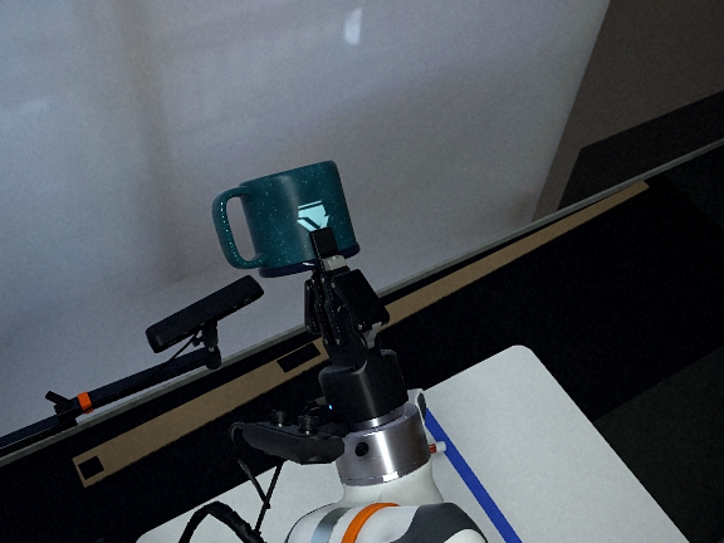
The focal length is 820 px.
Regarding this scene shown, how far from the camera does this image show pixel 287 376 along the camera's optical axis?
7.349 ft

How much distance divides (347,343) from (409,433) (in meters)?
0.097

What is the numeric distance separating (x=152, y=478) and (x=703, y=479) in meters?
1.435

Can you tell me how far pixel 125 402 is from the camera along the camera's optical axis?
6.994ft

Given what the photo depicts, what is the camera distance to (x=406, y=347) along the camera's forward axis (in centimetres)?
234.0

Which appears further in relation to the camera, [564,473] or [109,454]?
[109,454]

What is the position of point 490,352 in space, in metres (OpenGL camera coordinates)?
(0.373, -0.235, -2.351)

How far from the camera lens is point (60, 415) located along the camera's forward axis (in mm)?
1133

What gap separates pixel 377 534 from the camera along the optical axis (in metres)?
0.636

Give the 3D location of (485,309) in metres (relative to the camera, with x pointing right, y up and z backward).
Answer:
(0.373, -0.116, -2.445)

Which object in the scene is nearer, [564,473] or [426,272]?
[564,473]

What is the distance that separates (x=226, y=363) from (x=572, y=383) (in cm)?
97.4

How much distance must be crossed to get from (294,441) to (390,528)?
0.104 metres

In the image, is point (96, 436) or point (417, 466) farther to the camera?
point (96, 436)

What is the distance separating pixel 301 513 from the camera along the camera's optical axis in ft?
4.106

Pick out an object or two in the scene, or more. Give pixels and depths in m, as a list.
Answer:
- dark teal mug [319, 199]: 0.742 m

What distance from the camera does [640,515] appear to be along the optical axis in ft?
4.230

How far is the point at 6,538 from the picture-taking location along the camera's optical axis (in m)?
1.925
